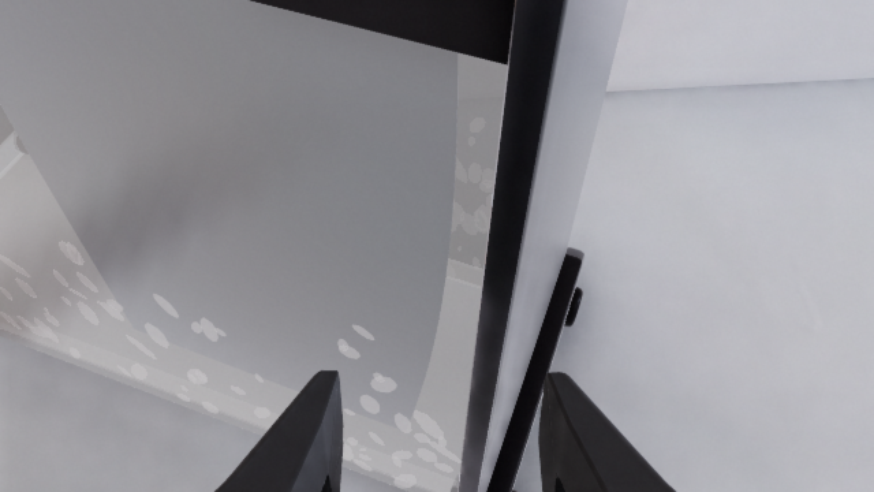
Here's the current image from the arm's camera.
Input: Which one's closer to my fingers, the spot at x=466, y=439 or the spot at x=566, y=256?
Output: The spot at x=466, y=439.
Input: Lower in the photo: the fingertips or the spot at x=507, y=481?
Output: The spot at x=507, y=481.
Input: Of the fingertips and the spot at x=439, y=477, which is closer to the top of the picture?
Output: The fingertips.
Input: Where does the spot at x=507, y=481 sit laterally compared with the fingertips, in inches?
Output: Right: 0.7 in.
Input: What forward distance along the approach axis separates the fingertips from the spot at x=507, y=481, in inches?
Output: Approx. 1.8 in.
